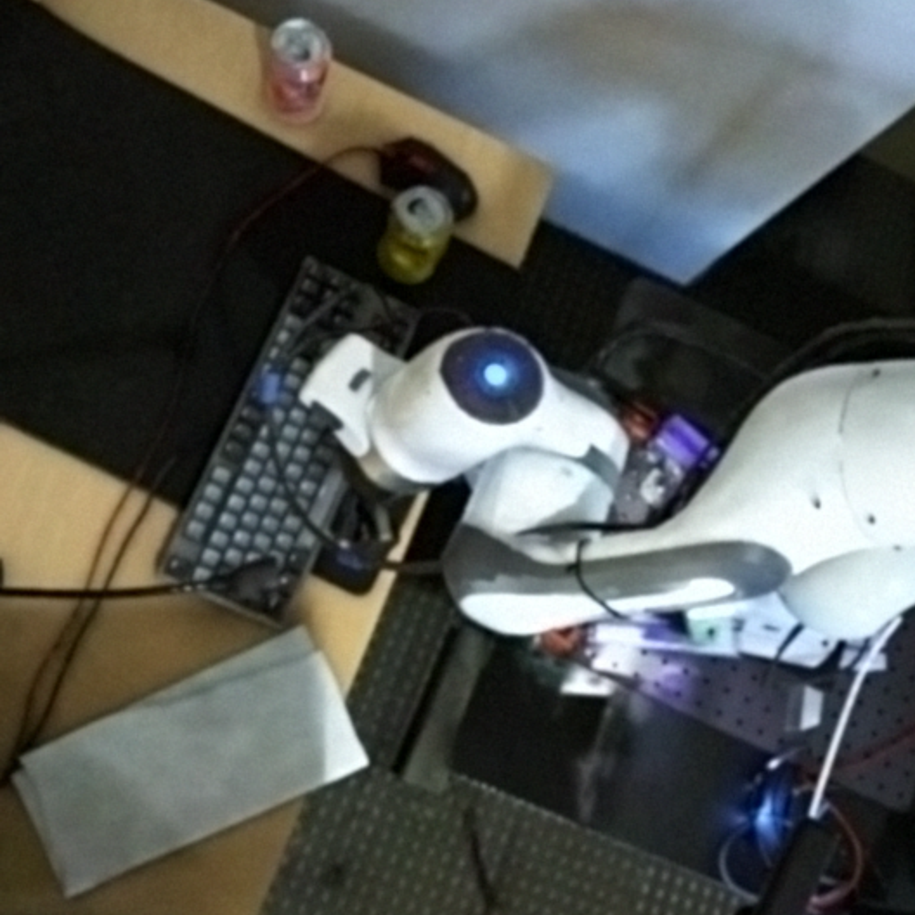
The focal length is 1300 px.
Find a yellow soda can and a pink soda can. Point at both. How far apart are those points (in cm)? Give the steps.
Yellow soda can: at (427, 243), depth ≈ 130.5 cm
Pink soda can: at (295, 89), depth ≈ 133.7 cm
Offset in the image plane ≈ 21.3 cm
Depth offset = 133.7 - 130.5 = 3.2 cm
Distance = √(offset in the image plane² + depth offset²) = √(21.3² + 3.2²) = 21.5 cm
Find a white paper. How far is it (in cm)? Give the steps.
Position in the image: (191, 739)
Edge pixels: (157, 693), (218, 830)
Size in the image = √((218 - 157)² + (830 - 693)²) = 150 px
Actual size ≈ 13.9 cm
Distance from the camera = focal length × actual size / size in the image = 1300 × 13.9 / 150 = 120.5 cm
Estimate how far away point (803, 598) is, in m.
1.017
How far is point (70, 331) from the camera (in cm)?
128.9
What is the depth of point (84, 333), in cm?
129.2
